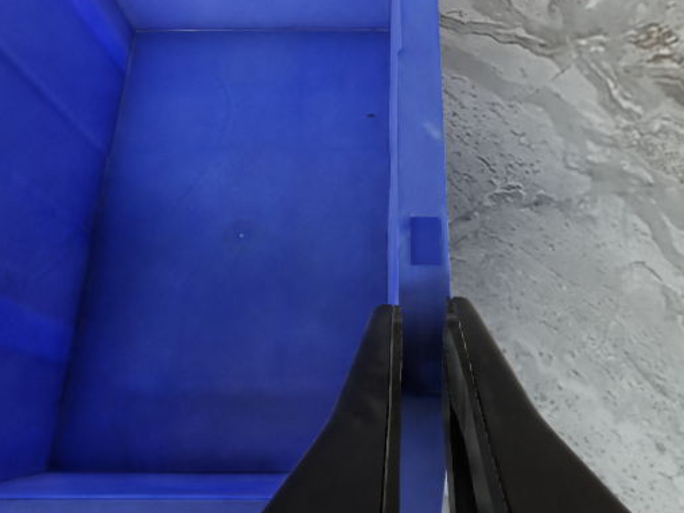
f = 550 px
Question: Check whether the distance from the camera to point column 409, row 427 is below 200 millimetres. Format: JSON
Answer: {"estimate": true}

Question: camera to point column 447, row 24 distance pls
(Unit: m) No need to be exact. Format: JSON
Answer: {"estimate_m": 0.27}

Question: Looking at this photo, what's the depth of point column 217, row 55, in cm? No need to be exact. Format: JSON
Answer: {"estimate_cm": 27}

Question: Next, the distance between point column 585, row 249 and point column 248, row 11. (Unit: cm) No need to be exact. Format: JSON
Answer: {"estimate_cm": 19}

